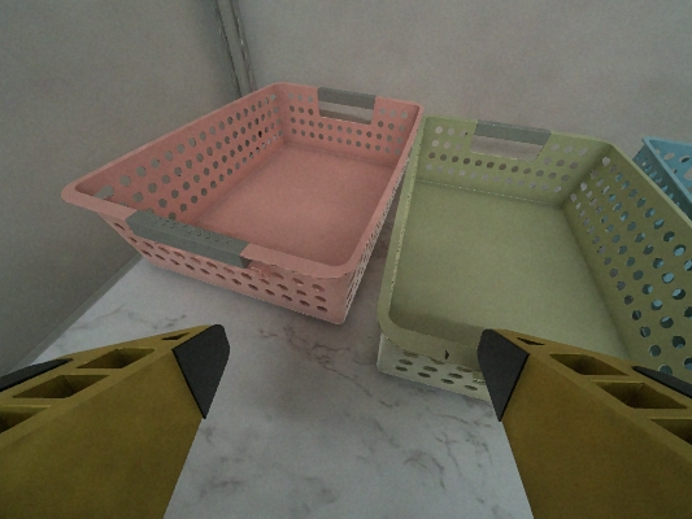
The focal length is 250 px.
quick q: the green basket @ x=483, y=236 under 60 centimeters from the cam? yes
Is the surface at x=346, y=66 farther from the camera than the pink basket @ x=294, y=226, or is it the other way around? surface at x=346, y=66
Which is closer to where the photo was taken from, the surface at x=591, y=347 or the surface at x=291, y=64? surface at x=591, y=347
